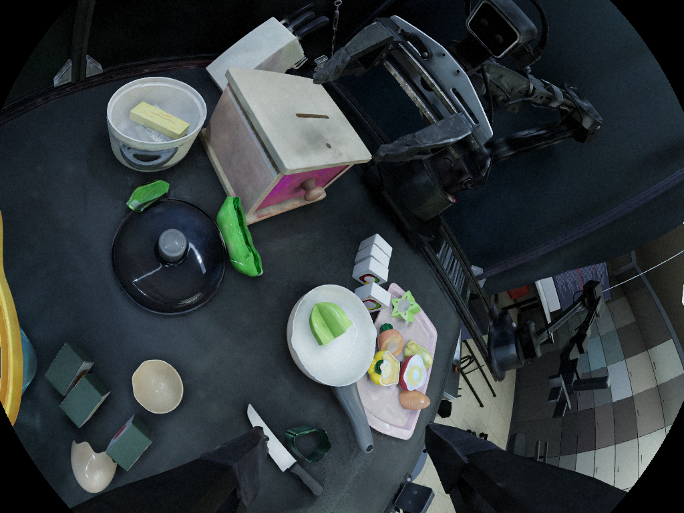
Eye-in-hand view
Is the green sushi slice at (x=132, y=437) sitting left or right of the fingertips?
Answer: left
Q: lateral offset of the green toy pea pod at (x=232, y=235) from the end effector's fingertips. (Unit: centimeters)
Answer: left by 11.1
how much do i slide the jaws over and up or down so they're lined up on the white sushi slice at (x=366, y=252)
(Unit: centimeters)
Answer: right by 3.3 and up by 2.2
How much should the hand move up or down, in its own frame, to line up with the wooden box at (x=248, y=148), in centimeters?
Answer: up by 14.6
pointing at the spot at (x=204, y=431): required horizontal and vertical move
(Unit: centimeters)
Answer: left by 12.5 and down by 10.5
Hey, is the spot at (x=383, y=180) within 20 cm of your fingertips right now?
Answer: no
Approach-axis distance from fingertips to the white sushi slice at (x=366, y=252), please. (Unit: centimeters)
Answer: 29.6
